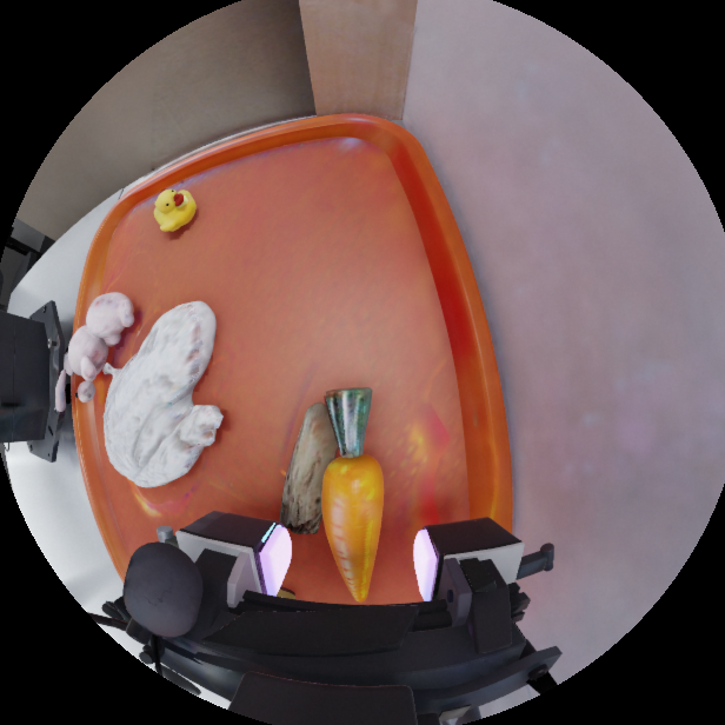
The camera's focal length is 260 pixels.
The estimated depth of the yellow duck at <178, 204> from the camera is 12 cm.
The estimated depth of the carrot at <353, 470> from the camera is 10 cm.
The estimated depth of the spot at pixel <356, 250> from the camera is 13 cm.
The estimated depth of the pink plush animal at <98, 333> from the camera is 11 cm.
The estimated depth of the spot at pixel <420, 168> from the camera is 13 cm.
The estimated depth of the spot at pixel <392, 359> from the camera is 13 cm.
